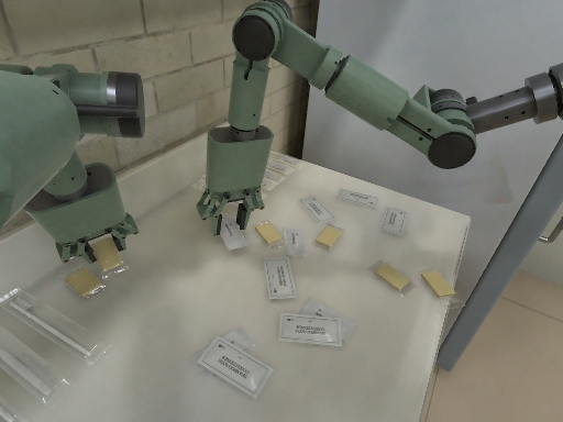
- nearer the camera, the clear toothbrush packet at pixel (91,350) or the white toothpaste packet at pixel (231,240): the clear toothbrush packet
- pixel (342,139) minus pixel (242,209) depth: 0.45 meters
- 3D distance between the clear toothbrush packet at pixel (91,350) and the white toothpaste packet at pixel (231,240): 0.27 meters
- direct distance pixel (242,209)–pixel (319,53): 0.30 meters
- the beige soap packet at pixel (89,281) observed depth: 0.57 meters
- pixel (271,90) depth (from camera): 1.03 meters
